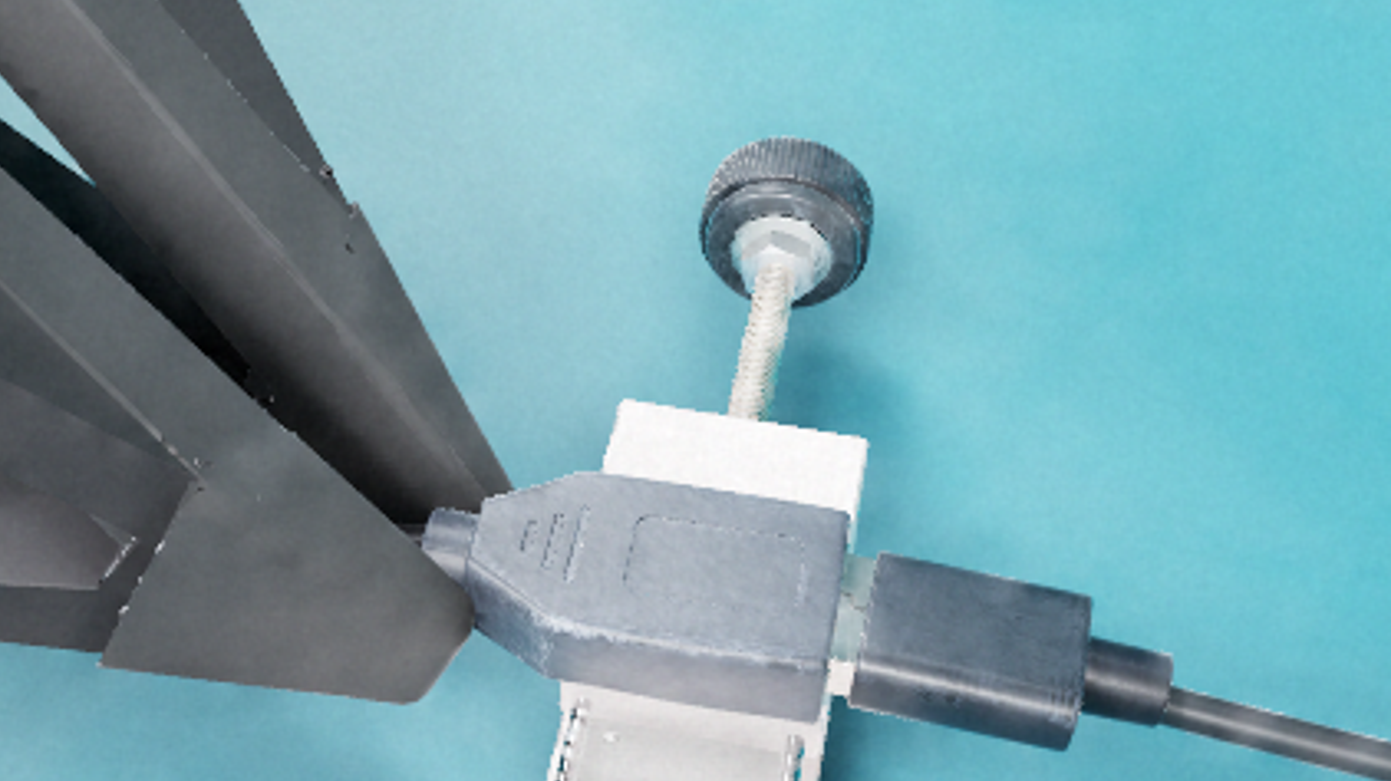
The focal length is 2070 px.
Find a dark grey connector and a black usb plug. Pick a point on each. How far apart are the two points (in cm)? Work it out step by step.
Dark grey connector: at (562, 568), depth ≈ 16.8 cm
Black usb plug: at (947, 644), depth ≈ 16.6 cm
Offset across the image ≈ 3.2 cm
Depth offset = 16.8 − 16.6 = 0.2 cm
Total distance = √(offset across the image² + depth offset²) = √(3.2² + 0.2²) = 3.2 cm
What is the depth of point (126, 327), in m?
0.150
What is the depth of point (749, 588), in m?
0.167
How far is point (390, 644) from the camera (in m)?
0.168
